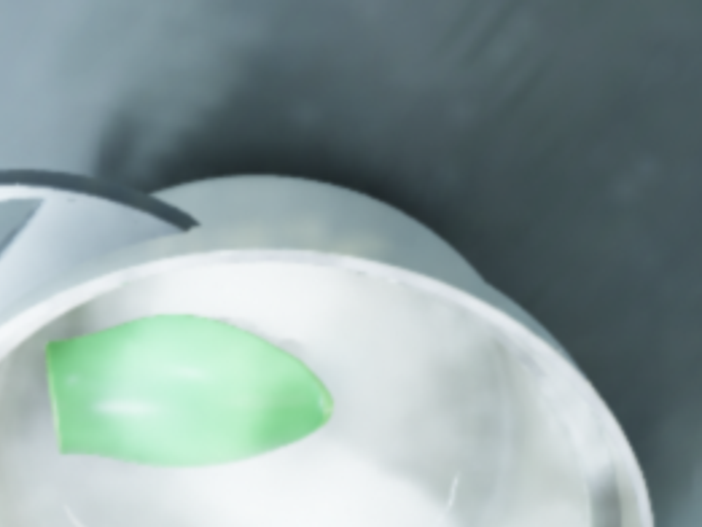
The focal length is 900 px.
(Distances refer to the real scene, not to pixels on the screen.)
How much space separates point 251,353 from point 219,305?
1.1 cm

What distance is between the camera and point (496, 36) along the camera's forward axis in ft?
0.54

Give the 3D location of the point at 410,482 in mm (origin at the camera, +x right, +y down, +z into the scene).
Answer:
(12, 47, 189)

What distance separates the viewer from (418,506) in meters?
0.19

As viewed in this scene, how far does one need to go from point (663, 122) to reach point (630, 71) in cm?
1.1

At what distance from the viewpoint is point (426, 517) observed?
0.628ft

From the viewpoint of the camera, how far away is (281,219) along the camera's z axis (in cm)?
13.3

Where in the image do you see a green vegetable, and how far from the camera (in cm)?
(184,388), 16.5 cm

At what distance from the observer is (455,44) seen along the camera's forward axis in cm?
16.3

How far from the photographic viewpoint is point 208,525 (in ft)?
0.61

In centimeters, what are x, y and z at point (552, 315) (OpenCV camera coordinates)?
(3.9, 1.1, 18.3)

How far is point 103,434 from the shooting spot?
16.8 centimetres

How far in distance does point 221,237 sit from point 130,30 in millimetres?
61

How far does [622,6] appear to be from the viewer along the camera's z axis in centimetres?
16.4
